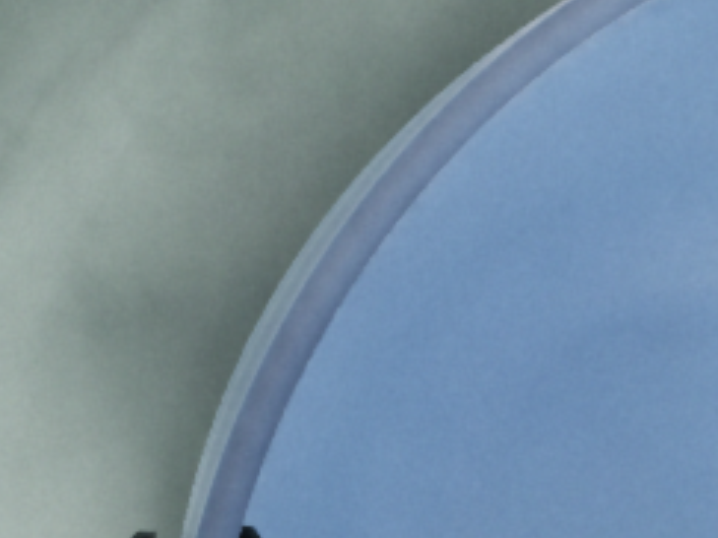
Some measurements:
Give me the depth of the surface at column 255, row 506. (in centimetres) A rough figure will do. 16 cm
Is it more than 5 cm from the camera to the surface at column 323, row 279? yep
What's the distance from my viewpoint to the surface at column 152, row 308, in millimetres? 182 mm
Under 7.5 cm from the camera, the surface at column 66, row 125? nope
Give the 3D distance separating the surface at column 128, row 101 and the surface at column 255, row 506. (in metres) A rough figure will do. 0.05 m
